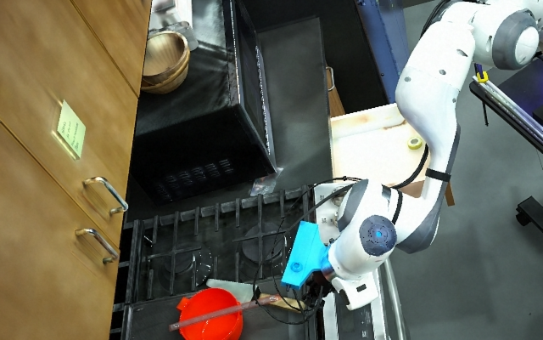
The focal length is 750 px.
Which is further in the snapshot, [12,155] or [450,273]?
[450,273]

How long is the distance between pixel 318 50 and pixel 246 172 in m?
0.512

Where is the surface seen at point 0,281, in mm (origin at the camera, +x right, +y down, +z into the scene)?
(-374, 154, 1034)

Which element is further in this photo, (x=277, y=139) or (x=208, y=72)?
(x=277, y=139)

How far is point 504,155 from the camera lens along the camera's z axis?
9.485 feet

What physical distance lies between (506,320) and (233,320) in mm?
1195

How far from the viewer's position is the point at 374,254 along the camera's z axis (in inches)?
50.64

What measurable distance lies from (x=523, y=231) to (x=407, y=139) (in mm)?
784

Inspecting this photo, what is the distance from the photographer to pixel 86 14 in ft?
4.850

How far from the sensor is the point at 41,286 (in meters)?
1.129

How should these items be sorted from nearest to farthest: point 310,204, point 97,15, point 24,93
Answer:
point 24,93 < point 97,15 < point 310,204

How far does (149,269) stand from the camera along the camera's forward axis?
195.4cm

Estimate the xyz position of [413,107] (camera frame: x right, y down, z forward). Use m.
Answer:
(0.254, -0.112, 1.341)

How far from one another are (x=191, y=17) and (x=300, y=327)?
91.0 centimetres

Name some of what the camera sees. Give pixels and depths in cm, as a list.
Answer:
- translucent strip [183,324]: 163.7 cm
- stove grate [240,205]: 191.2 cm

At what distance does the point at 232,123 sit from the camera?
186.0cm

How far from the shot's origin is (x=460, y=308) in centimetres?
258.0

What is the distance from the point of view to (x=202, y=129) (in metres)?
1.867
